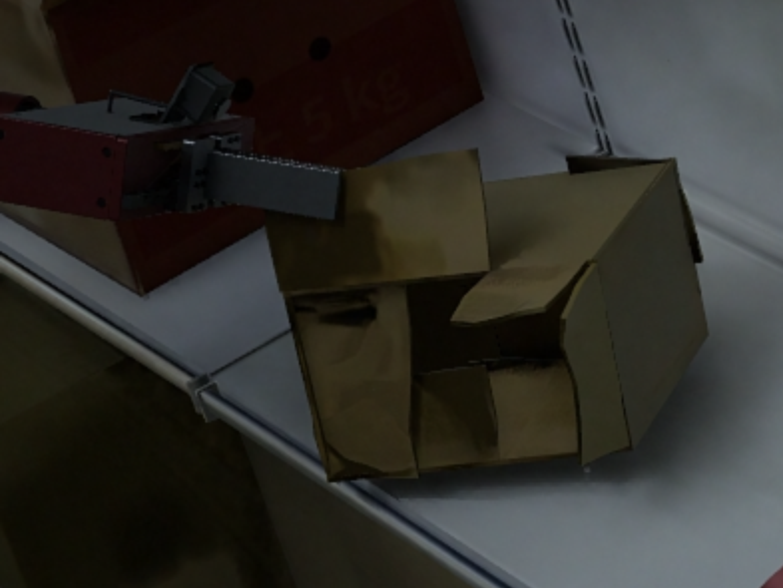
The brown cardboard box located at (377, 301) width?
0.22 metres.

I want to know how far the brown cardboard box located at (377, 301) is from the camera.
2.18 metres.

